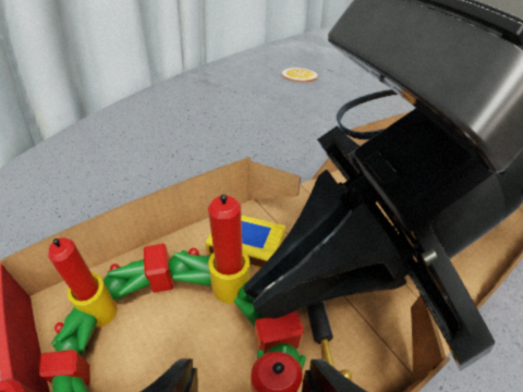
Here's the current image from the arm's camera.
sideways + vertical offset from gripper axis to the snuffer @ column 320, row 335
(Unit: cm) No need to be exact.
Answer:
The alignment correction needed for the snuffer @ column 320, row 335 in the gripper's frame is 4 cm to the right and 1 cm down.
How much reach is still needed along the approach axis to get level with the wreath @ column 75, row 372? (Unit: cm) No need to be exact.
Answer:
Around 4 cm forward.
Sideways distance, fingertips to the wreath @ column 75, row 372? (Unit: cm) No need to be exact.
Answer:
Roughly 9 cm to the left for the wreath @ column 75, row 372.
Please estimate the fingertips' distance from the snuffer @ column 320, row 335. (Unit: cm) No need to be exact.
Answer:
8 cm from the fingertips.
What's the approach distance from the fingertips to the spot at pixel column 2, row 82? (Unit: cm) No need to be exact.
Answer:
Still 21 cm.
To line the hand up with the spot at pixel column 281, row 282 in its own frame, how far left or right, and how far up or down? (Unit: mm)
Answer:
The alignment correction needed for the spot at pixel column 281, row 282 in the end effector's frame is 15 mm to the right and 26 mm up.
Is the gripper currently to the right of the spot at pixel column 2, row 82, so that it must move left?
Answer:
yep
